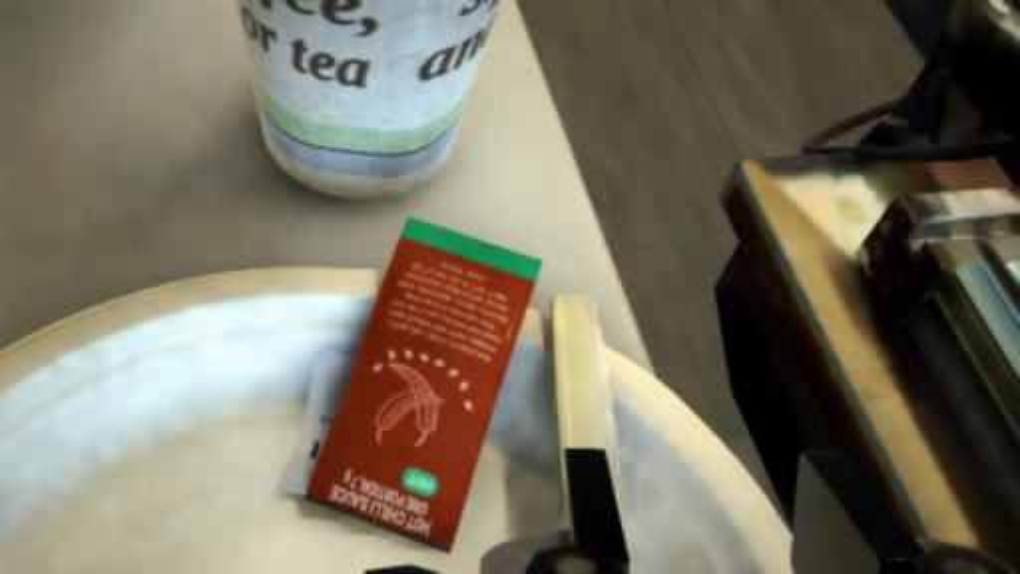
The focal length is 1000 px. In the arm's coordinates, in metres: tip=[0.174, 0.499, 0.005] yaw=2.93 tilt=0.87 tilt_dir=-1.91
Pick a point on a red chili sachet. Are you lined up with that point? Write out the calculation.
Red chili sachet: pixel (431, 445)
Going straight down, the gripper lands: below the picture
Gap right in the picture ≈ -0.040 m
Gap up in the picture ≈ 0.042 m
Picture right, in the arm's axes = (cos(yaw), sin(yaw)) = (cos(2.93), sin(2.93)) = (-0.978, 0.210)
Picture up, in the arm's axes = (-sin(yaw), cos(yaw)) = (-0.210, -0.978)
Move = gap right · picture right + gap up · picture up = -0.040 · (-0.978, 0.210) + 0.042 · (-0.210, -0.978) = (0.030, -0.049) m
Goal = tip + move = (0.174, 0.499) + (0.030, -0.049) = (0.204, 0.450) m
Length of the move = √(0.030² + (-0.049)²) = 0.057 m
Lined up (within 0.02 m)? 0.057 ≥ 0.02, so no
